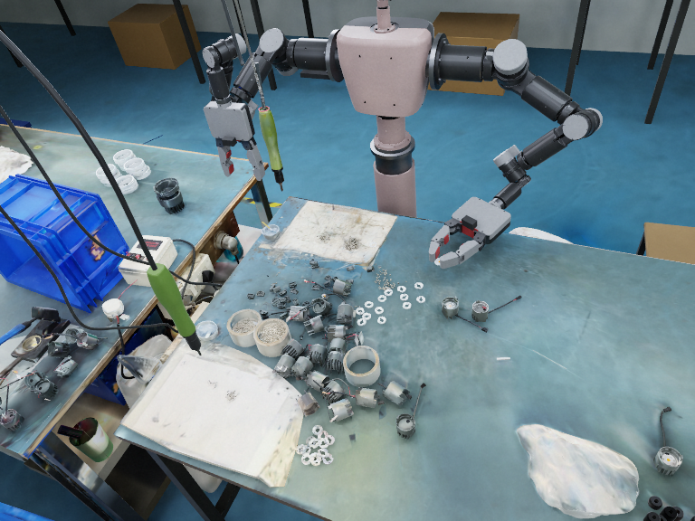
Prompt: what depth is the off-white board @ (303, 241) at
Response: 5.8 ft

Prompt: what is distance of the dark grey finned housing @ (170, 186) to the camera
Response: 6.5 ft

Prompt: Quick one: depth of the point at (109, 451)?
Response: 5.5 ft

